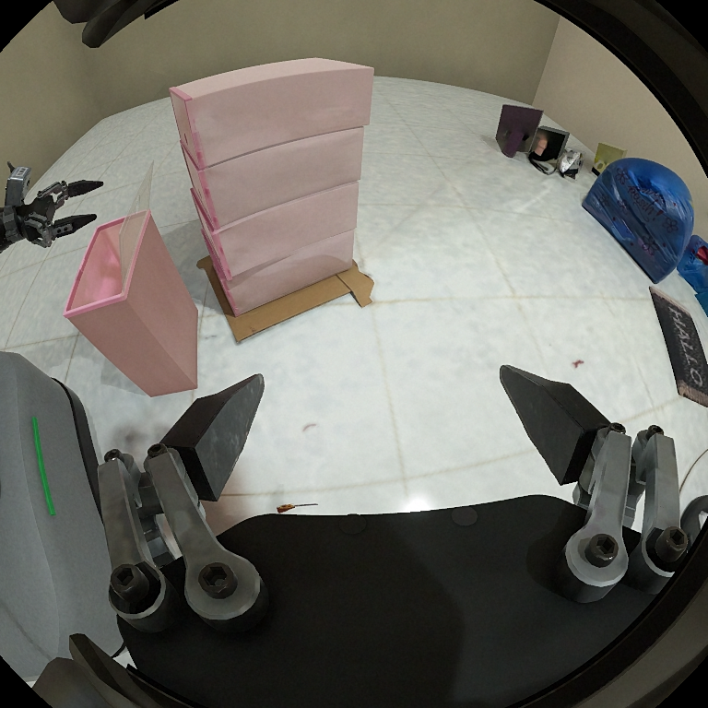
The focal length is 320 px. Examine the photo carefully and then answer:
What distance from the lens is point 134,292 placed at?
0.368 metres

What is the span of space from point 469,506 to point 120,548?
5.9 centimetres

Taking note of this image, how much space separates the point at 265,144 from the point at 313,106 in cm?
9.7

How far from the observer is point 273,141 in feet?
1.322

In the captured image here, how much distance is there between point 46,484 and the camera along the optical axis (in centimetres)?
26.8

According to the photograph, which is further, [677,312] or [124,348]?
[677,312]

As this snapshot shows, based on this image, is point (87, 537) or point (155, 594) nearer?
point (155, 594)

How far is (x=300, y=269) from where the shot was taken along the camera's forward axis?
2.207ft

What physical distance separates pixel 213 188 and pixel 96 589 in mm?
605

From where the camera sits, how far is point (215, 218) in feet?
1.486

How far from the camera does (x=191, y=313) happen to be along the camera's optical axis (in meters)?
0.629

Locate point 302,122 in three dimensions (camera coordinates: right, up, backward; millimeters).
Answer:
(-79, 357, -400)

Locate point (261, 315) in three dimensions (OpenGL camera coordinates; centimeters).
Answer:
(-20.1, 8.3, -67.1)

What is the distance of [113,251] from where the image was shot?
0.467 meters

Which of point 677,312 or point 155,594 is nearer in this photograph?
point 155,594

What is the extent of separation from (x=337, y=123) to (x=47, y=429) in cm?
68.3

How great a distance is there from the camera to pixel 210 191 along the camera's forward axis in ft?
1.351

